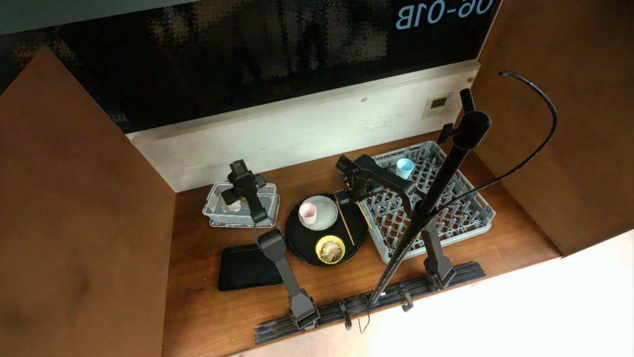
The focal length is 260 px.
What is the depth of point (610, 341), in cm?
143.9
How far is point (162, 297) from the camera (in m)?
1.020
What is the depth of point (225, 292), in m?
1.018
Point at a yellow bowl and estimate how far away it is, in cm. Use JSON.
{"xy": [320, 243], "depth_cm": 110.1}
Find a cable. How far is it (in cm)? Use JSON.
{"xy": [543, 96], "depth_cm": 29.2}
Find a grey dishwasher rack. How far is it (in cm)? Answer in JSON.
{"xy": [489, 214], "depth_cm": 107.9}
